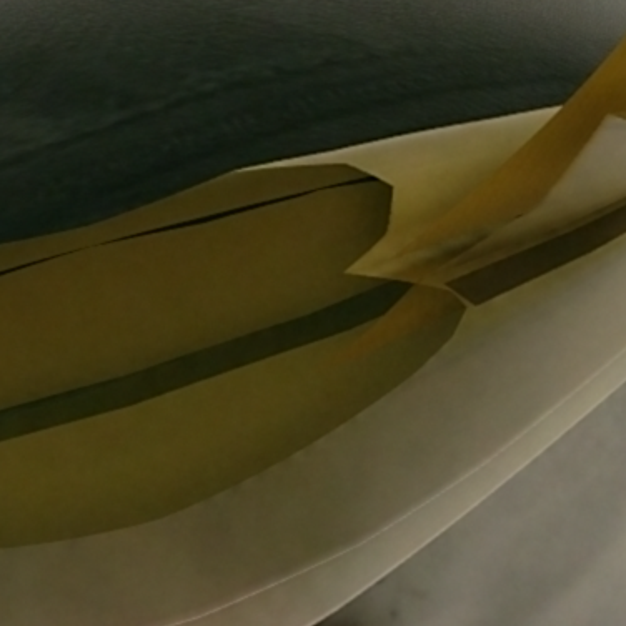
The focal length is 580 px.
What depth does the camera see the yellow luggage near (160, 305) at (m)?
The yellow luggage near (160, 305) sits about 0.020m away.

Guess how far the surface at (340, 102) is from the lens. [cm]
Somewhere near 6.7cm.

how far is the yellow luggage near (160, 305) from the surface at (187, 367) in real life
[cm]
Best guess: 13.4cm.

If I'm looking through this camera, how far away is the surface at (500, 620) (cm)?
The depth is 12.1cm.

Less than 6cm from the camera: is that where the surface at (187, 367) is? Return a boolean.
False

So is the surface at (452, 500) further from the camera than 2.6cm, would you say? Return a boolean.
True

